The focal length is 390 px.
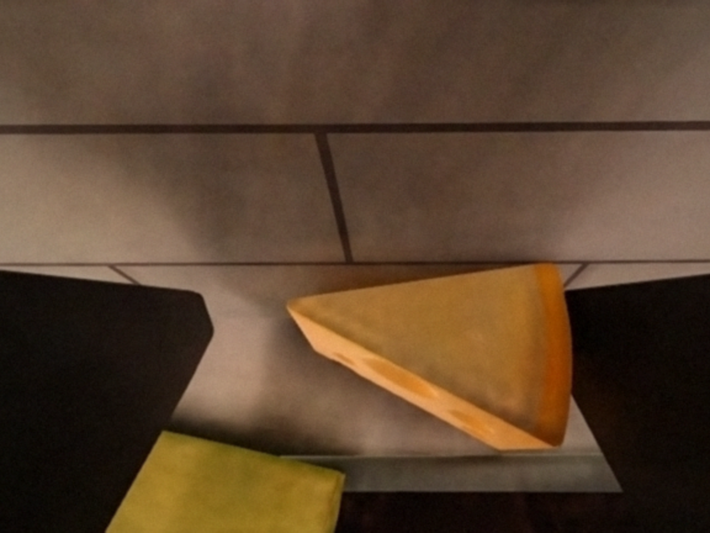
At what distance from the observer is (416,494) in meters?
0.089

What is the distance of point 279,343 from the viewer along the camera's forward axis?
0.364 feet

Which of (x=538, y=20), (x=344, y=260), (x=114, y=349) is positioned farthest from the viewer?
(x=344, y=260)

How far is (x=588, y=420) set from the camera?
0.217 ft

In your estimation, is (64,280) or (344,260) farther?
(344,260)

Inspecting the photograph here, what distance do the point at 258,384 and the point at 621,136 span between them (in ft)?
0.318

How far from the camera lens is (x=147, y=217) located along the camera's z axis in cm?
6.8

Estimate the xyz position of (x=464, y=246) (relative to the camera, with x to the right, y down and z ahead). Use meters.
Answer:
(0.021, -0.004, 0.073)

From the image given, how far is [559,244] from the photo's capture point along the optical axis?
0.071m

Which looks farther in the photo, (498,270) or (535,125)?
(498,270)

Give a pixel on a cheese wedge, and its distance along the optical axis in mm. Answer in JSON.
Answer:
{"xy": [508, 395], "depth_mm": 67}

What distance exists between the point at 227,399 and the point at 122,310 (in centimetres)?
5.3

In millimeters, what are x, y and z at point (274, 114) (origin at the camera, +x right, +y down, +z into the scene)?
(-9, -18, 46)

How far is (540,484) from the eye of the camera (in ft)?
0.286

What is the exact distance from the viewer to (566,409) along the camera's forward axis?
65 millimetres

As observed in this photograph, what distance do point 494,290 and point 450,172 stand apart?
32mm

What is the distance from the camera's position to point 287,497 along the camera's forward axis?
8.5cm

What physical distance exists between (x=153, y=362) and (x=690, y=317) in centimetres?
7.8
